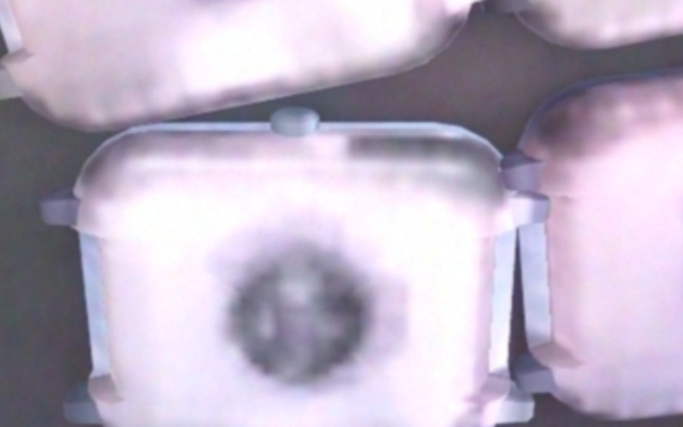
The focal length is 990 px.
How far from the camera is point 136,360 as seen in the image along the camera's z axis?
100mm

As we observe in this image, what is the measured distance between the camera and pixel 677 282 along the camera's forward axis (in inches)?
3.82

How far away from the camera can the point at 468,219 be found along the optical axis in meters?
0.094

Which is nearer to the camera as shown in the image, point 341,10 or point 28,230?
point 341,10

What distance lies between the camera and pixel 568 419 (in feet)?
0.384

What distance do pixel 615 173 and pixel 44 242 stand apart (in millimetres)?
60

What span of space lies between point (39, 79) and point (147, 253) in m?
0.019

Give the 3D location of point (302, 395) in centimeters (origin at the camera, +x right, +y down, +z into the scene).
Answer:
(-0.4, 1.9, 10.2)

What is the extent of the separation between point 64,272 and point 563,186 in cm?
5.5

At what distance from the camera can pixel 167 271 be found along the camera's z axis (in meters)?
0.096

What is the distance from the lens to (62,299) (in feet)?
0.363

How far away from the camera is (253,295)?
0.319ft

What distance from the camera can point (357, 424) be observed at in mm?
103

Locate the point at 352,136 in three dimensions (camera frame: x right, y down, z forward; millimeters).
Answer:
(1, -7, 95)

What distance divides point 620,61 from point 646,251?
0.020m

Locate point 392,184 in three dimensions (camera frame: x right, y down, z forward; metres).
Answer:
(0.005, -0.003, 0.093)

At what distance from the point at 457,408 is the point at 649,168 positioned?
3.1 cm

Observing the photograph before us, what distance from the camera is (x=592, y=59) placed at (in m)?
0.100
